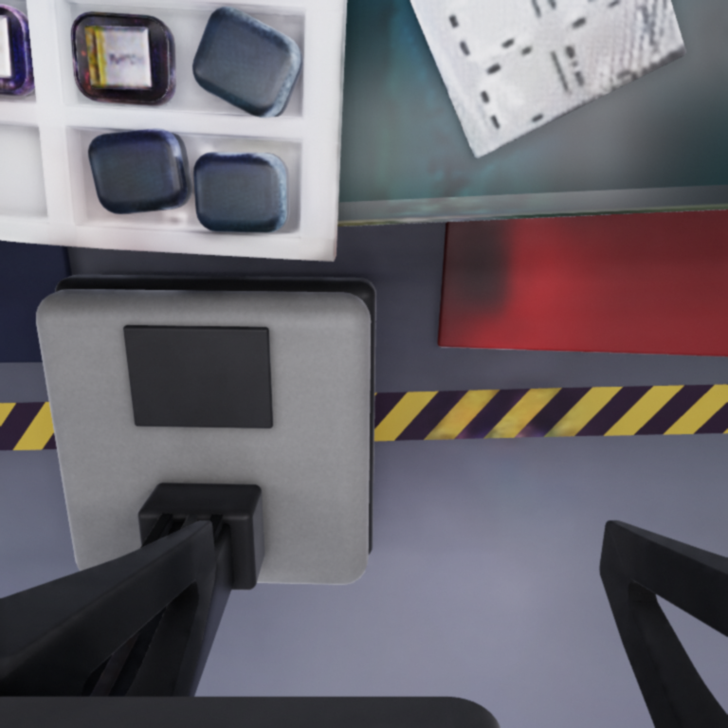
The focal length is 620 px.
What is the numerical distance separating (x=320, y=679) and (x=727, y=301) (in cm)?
105.0

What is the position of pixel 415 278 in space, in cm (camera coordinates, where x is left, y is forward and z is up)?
(-8.5, 100.8, 14.0)

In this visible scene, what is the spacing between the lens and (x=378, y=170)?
1.068 feet

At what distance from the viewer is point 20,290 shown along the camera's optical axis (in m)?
1.008

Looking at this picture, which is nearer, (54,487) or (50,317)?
(50,317)

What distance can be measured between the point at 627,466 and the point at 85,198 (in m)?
1.038

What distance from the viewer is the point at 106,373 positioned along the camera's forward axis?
867 millimetres

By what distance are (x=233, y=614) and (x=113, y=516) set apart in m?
0.412

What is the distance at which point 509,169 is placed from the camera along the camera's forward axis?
32.4 centimetres

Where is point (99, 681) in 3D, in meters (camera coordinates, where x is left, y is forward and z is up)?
(0.244, 0.568, -0.292)

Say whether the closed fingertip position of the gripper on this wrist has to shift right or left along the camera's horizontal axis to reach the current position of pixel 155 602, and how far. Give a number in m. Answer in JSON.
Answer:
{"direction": "left", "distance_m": 0.046}

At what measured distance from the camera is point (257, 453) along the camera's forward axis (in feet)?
2.953

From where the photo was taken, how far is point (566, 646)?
1.238 metres

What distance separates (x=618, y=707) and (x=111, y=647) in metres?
1.487

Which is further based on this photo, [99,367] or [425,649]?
[425,649]

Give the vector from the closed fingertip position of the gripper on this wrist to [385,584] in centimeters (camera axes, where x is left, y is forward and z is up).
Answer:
(-3.1, 105.7, -38.7)

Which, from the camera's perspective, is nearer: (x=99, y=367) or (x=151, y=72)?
(x=151, y=72)

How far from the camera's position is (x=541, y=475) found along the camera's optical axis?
111.8 cm

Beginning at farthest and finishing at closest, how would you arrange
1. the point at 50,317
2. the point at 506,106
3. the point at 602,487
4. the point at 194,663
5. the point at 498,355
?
1. the point at 602,487
2. the point at 498,355
3. the point at 50,317
4. the point at 506,106
5. the point at 194,663

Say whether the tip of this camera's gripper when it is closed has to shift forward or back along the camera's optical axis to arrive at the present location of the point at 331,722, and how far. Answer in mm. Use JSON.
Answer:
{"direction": "back", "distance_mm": 83}

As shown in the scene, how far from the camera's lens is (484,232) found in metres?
0.968

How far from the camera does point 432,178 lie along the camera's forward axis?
32.6 centimetres

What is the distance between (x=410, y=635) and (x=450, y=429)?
45.6 centimetres

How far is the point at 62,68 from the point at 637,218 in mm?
879

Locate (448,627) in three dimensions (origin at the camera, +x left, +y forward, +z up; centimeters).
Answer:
(-16.9, 122.8, -52.4)

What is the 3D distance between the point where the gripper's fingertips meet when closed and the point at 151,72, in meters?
0.259

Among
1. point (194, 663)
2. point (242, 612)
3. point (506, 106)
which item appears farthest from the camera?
point (242, 612)
